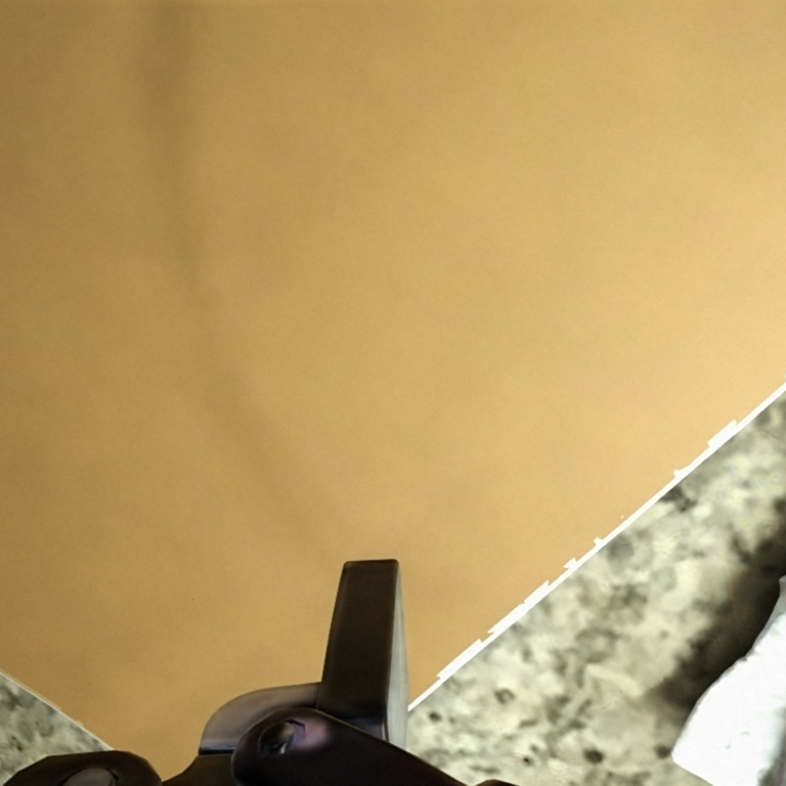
Along the gripper's pointing direction, how far is the fingertip plane from the surface at (304, 367)?
A. 13.9 cm
B. 50.7 cm
C. 7.3 cm
D. 26.6 cm
=> A
Is the surface at (501, 59) to the gripper's left or to its right?
A. left
B. right
=> A
Is the surface at (304, 367) further left than the gripper is?
A. Yes
B. No
=> A
